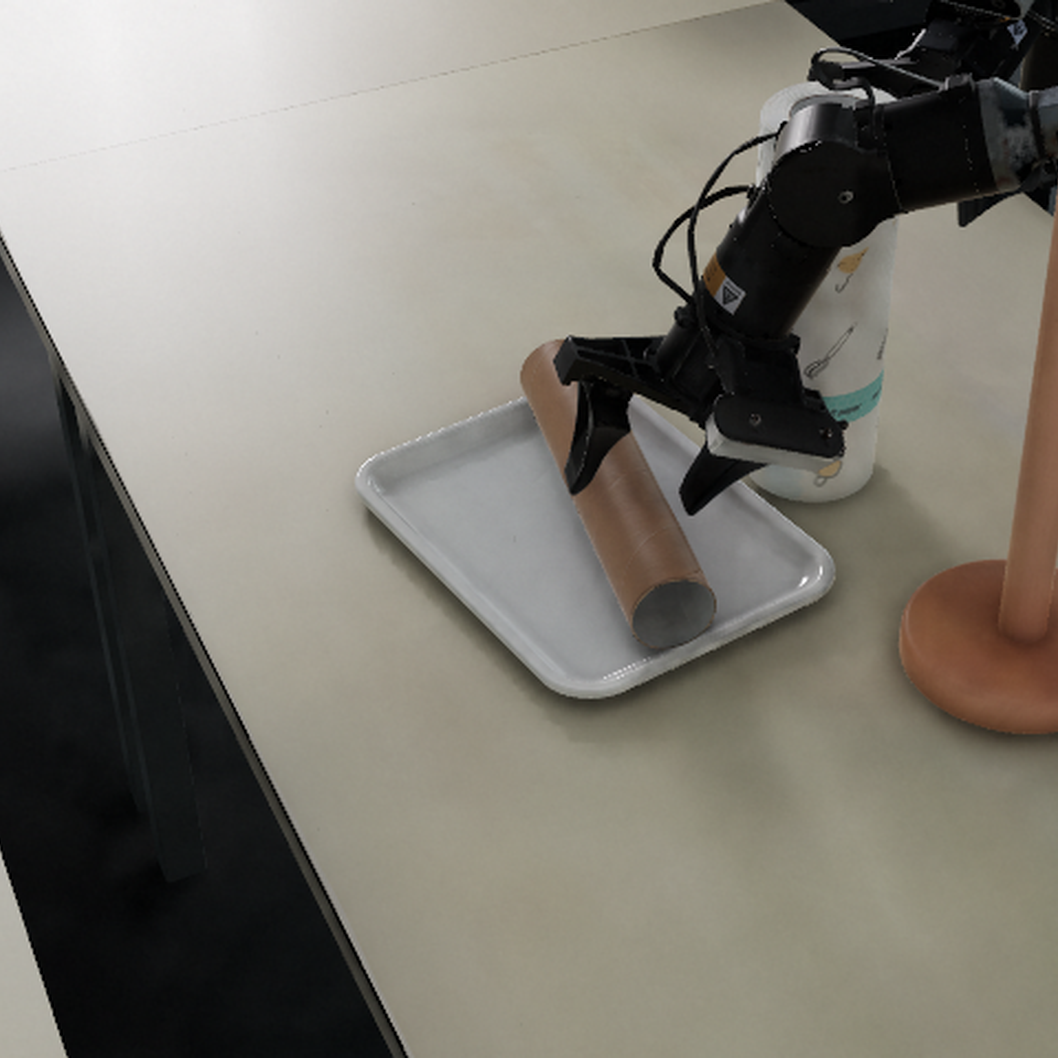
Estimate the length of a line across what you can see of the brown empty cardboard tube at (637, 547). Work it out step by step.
Physical span ≈ 5.0 cm
Opposite edges: (602, 565), (681, 526)
Span in pixels = √((681 − 602)² + (565 − 526)²) = 88 px
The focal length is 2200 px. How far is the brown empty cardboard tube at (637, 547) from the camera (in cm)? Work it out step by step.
Distance from the camera = focal length × physical span / span in pixels = 2200 × 5.0 / 88 = 125.0 cm
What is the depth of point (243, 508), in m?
1.339
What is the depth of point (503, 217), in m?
1.616
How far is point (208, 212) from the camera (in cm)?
162.1
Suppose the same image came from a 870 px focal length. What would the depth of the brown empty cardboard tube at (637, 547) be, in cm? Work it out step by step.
Distance from the camera = focal length × physical span / span in pixels = 870 × 5.0 / 88 = 49.4 cm
